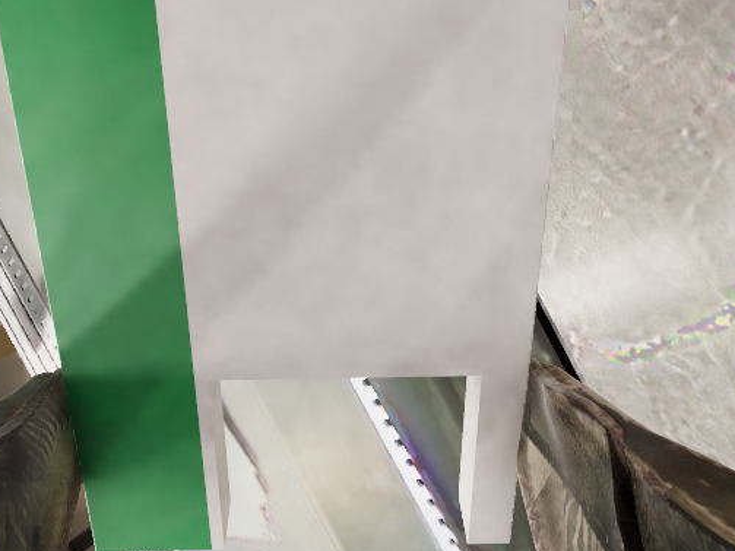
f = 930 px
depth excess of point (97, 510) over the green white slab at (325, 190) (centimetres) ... 2.5
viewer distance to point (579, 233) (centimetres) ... 32.0
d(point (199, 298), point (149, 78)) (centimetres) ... 3.1
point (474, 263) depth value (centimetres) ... 12.8
